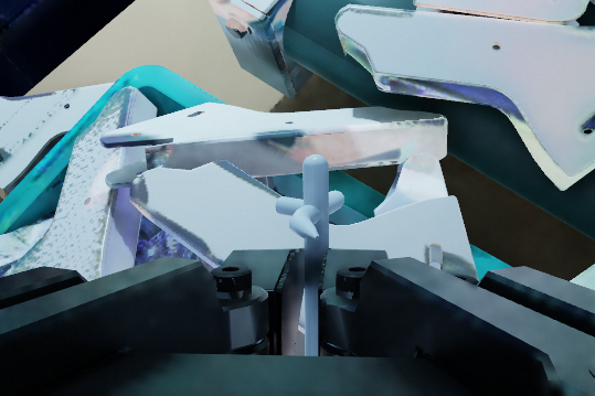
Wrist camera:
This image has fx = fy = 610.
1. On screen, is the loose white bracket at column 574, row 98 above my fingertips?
yes
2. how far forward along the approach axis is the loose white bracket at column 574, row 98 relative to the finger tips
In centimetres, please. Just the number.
9.4
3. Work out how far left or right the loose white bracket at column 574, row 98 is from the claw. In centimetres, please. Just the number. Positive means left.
-9.8
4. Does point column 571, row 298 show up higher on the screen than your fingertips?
no
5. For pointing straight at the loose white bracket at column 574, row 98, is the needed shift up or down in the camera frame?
up
